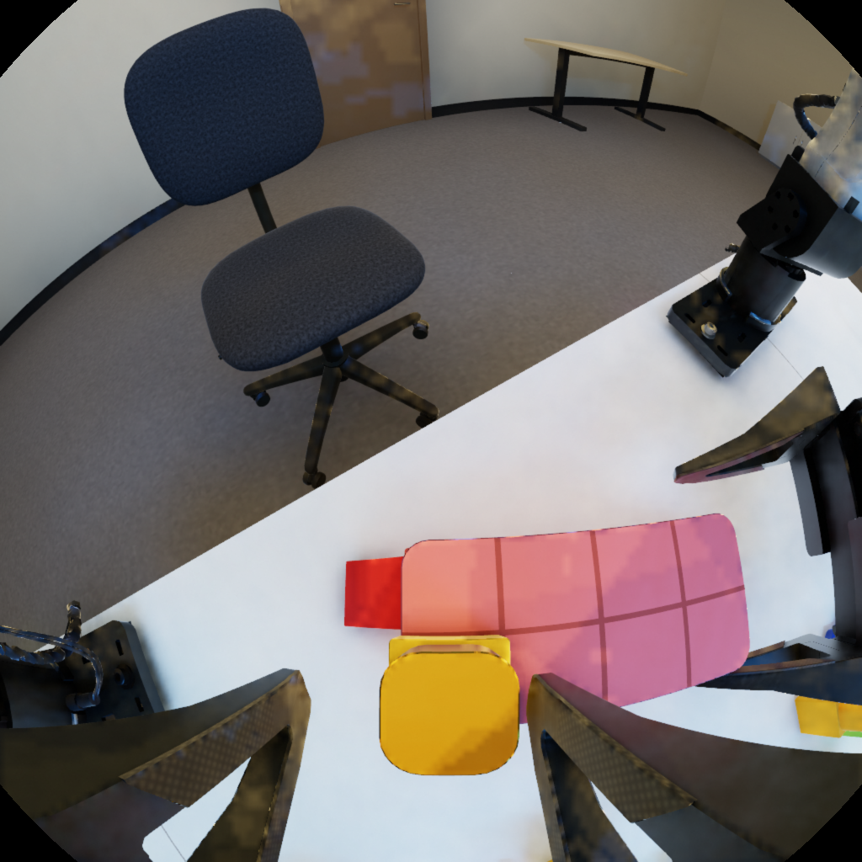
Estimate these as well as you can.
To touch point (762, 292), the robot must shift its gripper 26.2 cm right, 16.6 cm up and 14.0 cm forward.
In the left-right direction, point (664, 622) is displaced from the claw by 7.9 cm right.
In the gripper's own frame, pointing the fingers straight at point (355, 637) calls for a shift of 3.4 cm left and 4.4 cm down.
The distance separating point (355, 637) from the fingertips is 10.9 cm.
